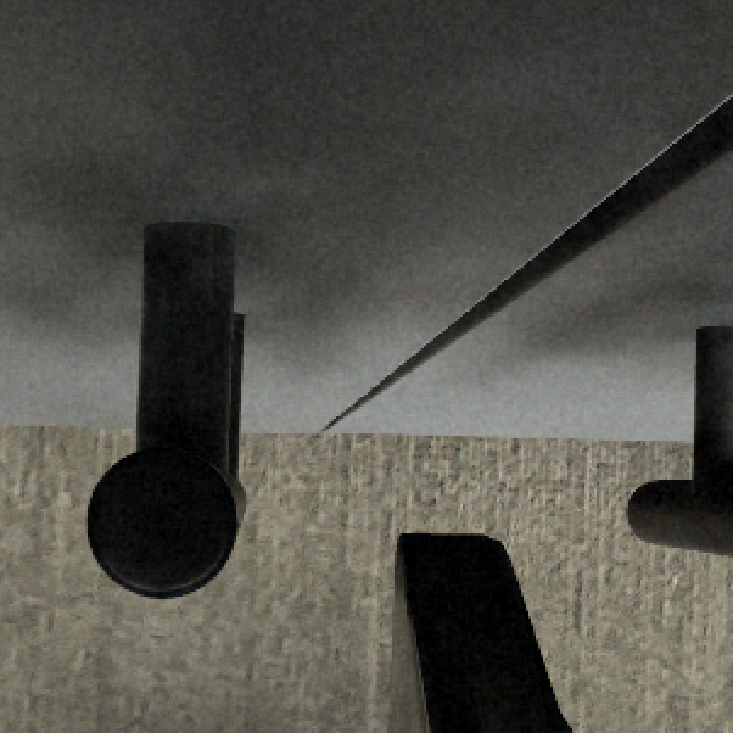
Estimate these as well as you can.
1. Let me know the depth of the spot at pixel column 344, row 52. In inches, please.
3.6 inches
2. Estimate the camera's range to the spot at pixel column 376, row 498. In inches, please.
33.4 inches
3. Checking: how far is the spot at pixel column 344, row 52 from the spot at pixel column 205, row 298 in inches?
2.4 inches
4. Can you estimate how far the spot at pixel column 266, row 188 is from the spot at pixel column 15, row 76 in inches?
1.5 inches
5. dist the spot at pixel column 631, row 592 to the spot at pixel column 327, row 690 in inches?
7.1 inches
